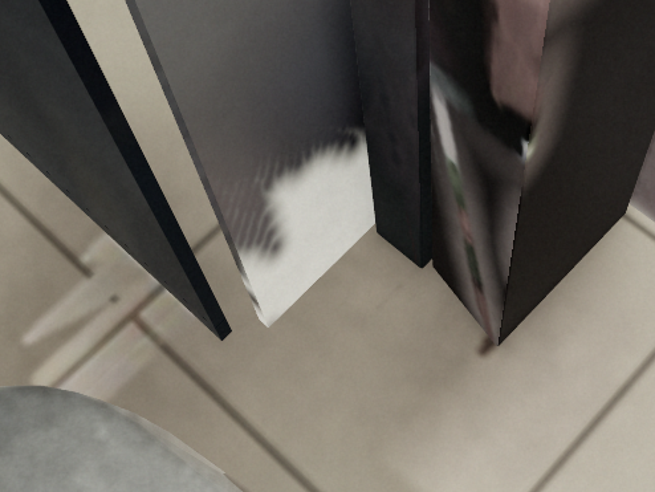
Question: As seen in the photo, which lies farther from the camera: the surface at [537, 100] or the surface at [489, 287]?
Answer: The surface at [489, 287] lies farther out.

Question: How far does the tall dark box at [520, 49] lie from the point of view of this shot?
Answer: I'd say 64.8 centimeters.

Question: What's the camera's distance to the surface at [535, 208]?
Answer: Its depth is about 85.0 centimeters.

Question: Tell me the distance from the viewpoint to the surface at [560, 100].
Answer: 71.3 centimeters from the camera.

